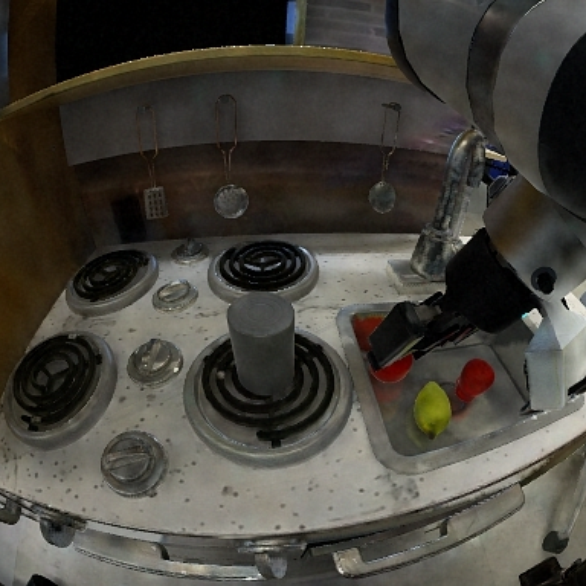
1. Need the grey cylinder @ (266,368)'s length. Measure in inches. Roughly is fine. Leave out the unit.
3
